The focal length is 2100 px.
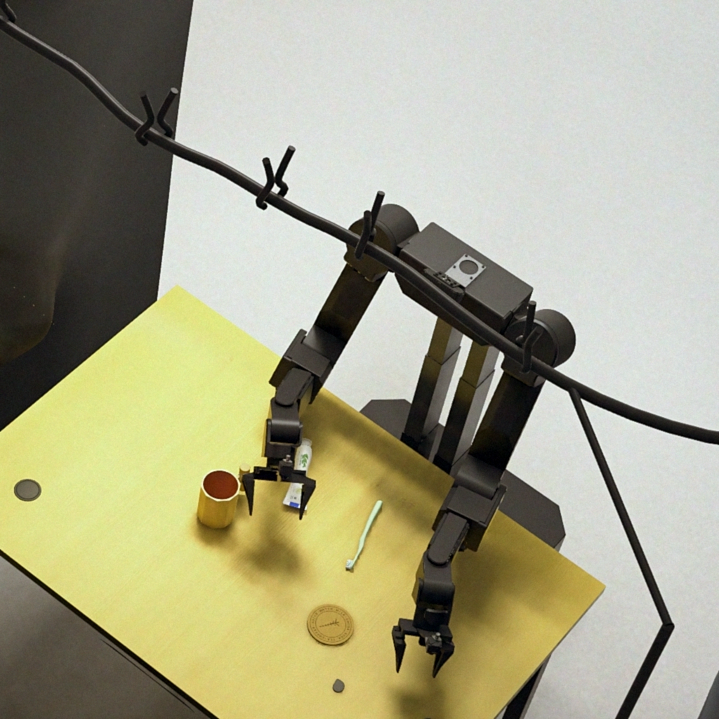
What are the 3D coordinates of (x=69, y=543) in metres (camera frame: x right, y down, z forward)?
(-0.598, 0.380, 4.336)

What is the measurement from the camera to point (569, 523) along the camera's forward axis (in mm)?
5497

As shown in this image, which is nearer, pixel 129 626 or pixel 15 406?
pixel 129 626

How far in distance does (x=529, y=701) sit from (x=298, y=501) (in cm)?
79.0

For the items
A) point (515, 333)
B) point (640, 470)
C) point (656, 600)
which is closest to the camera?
point (656, 600)

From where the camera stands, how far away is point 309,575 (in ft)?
14.36

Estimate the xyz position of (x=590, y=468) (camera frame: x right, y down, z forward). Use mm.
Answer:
(619, 292, 5622)

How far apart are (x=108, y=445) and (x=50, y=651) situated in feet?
2.49

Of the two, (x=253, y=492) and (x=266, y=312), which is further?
(x=266, y=312)

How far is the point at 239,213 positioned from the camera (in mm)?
6006

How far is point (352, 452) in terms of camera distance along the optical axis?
15.069ft

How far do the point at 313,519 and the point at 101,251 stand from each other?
93.7cm

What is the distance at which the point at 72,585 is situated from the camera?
14.025 ft

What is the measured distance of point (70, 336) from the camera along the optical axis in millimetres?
5099

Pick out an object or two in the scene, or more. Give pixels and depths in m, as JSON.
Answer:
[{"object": "beige cup", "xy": [217, 503], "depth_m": 4.340}, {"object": "round coaster", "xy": [339, 622], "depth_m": 4.309}]

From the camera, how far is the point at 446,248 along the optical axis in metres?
4.29

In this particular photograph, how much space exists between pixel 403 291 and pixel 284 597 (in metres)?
0.68

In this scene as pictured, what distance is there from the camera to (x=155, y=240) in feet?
17.21
